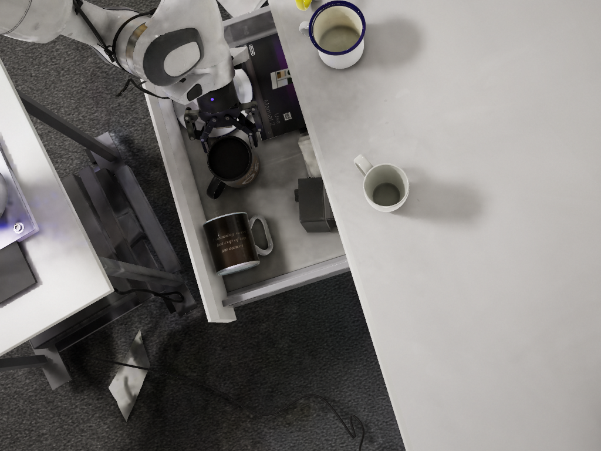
How far from the camera would you say the dark mug seen at (x=237, y=246) is? 1.3 meters
Depth estimate for the white mug seen at (x=338, y=23), please. 1.2 meters
Depth of the spot at (x=547, y=188) from the viewer? 1.1 meters
distance from camera to the spot at (x=37, y=399)? 2.1 meters
